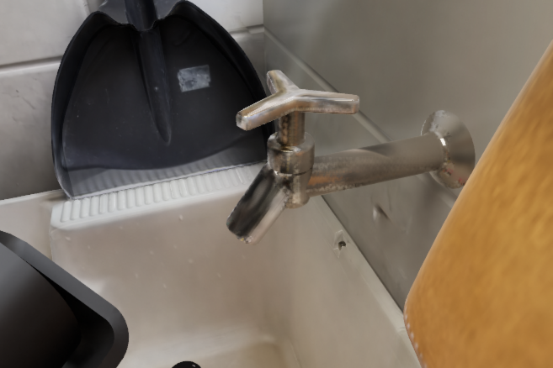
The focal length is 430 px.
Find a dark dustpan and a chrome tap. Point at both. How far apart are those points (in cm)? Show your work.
Dark dustpan: pixel (140, 86), depth ≈ 49.4 cm
Chrome tap: pixel (293, 185), depth ≈ 21.1 cm
Gap across the image ≈ 17.0 cm
Depth gap = 49.4 − 21.1 = 28.3 cm
Distance = √(gap across the image² + depth gap²) = √(17.0² + 28.3²) = 33.0 cm
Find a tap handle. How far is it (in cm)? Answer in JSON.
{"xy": [286, 101], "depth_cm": 18.9}
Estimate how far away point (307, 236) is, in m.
0.473
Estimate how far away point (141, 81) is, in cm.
49.3
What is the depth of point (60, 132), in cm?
48.7
